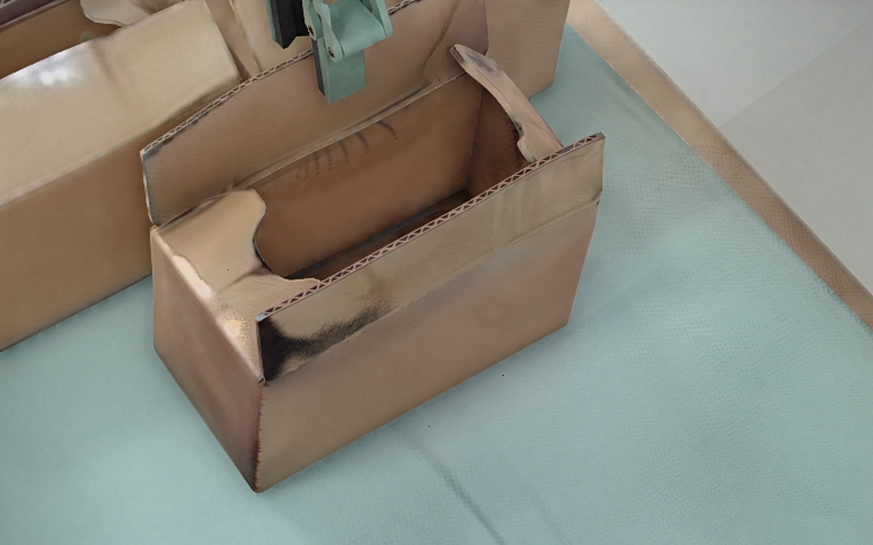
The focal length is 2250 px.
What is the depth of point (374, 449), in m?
1.283
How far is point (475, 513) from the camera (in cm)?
126.7
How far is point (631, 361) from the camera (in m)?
1.323
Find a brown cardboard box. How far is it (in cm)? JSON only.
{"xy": [405, 302], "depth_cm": 116.9}
